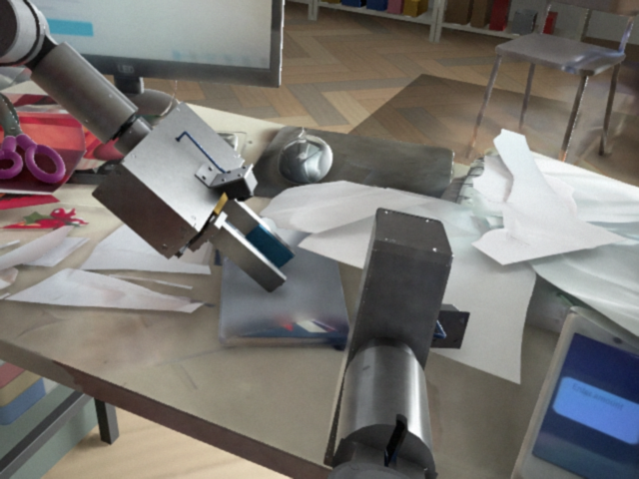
How far off is the white paper sheet near (x=346, y=199) from whoever took this picture? Measure in centimetres.

71.8 cm

What distance separates the white paper sheet near (x=346, y=199) from the computer mouse near (x=300, y=155)? Measure in centimetres.

13.5 cm

Judging from the image, how far is pixel (x=90, y=299) from the pointed white paper offcut near (x=116, y=289)? Measure in centimetres.

2.6 cm

Any idea how far pixel (x=412, y=440) is from pixel (x=200, y=256)? Measure in centimetres.

43.8 cm

